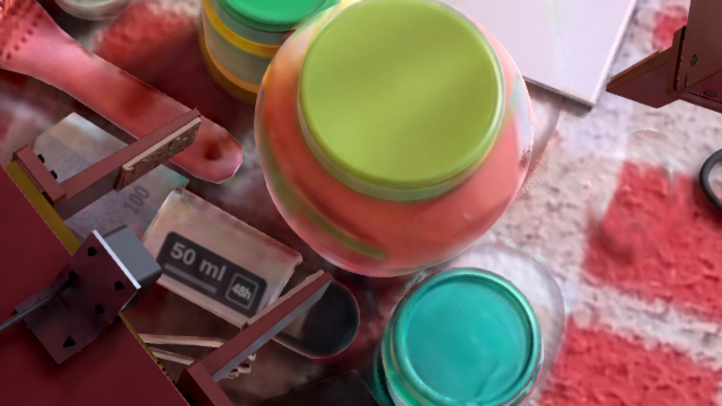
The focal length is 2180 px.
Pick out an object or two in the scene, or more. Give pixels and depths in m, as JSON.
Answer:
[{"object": "nail clipper", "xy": [183, 338], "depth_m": 0.971}, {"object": "dark grey hair tie", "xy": [710, 162], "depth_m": 1.015}]

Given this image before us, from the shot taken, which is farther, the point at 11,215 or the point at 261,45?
the point at 261,45

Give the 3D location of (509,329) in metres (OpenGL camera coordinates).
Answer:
(0.063, -0.054, -0.922)

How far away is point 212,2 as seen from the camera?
0.950m

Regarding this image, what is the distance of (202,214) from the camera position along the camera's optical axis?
3.169 feet

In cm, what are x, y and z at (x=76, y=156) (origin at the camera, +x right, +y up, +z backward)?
(-13.0, 2.1, -99.8)

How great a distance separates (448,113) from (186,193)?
150 mm

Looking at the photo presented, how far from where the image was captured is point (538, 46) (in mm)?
1026

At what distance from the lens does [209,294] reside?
0.959 m

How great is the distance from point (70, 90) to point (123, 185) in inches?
6.12

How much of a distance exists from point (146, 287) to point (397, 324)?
15.6 centimetres

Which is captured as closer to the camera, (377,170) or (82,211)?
(377,170)

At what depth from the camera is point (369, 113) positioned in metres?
0.875

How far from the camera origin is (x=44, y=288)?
31.64 inches

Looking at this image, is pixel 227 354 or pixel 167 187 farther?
pixel 167 187

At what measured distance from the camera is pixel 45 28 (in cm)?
100.8

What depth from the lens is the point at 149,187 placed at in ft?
3.273

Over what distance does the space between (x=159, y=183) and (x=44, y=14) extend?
3.79 inches
